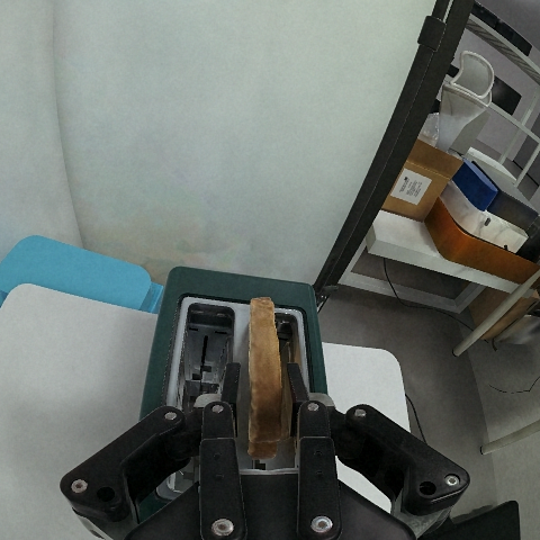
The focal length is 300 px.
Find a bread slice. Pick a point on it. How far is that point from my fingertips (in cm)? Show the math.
Where the fingertips would meet: at (263, 379), depth ~ 15.9 cm
Bread slice: at (260, 349), depth ~ 15.2 cm
Forward = object depth - fingertip depth = 15.2 - 15.9 = -0.7 cm
Right of the fingertips ~ -0.2 cm
Down from the fingertips ~ -2.0 cm
Total distance = sqrt(forward**2 + right**2 + down**2) = sqrt((-0.7)**2 + (-0.2)**2 + (-2.0)**2) = 2.1 cm
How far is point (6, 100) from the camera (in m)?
0.36
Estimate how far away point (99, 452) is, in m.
0.08
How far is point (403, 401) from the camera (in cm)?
36.5
